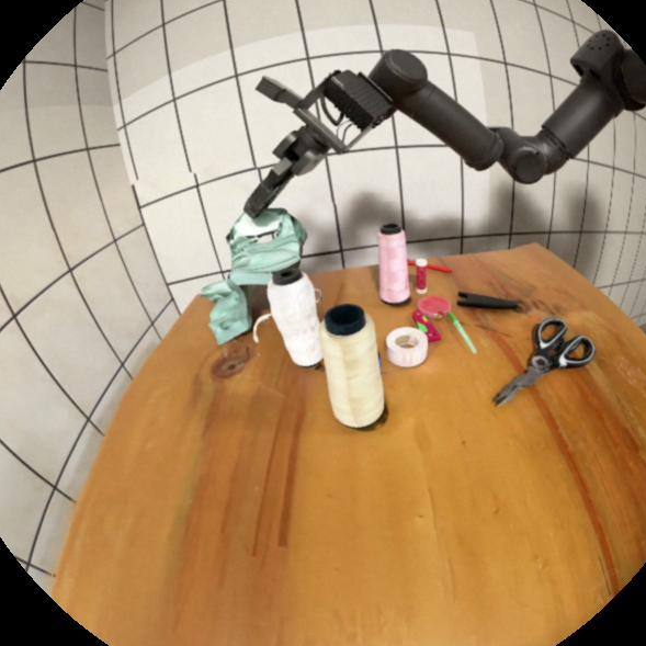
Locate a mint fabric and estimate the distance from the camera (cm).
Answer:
(231,306), 50.5 cm

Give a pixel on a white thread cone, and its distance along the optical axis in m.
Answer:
(298, 338), 0.325 m

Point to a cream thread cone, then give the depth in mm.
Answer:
[359, 343], 211 mm

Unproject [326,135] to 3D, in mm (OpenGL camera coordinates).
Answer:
(3, 255, -316)

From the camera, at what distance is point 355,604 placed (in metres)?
0.13

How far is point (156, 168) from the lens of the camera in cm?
70.9

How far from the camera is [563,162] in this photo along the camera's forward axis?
0.29 m

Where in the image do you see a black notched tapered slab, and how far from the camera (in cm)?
(482,299), 39.8 cm

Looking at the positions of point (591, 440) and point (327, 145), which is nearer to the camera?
point (591, 440)

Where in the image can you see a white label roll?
(393, 344)

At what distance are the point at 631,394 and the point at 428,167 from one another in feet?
2.61

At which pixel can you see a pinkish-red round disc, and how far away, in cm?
[430,306], 41.3 cm

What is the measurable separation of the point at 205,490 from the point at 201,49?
1066 mm

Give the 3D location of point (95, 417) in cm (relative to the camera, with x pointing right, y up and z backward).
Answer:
(-61.0, -25.8, -53.5)

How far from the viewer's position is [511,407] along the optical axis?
0.24 meters

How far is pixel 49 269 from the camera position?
432 mm

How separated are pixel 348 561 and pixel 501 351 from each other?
307 mm

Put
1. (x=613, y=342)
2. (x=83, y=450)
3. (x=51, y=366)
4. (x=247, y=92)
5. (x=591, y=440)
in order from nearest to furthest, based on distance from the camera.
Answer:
(x=591, y=440)
(x=613, y=342)
(x=51, y=366)
(x=83, y=450)
(x=247, y=92)

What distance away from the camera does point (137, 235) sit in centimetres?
79.2

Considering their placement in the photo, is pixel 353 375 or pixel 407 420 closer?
pixel 353 375

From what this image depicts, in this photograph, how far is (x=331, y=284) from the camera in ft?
1.79

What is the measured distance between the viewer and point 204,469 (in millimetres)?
255

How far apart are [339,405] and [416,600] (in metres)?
0.19
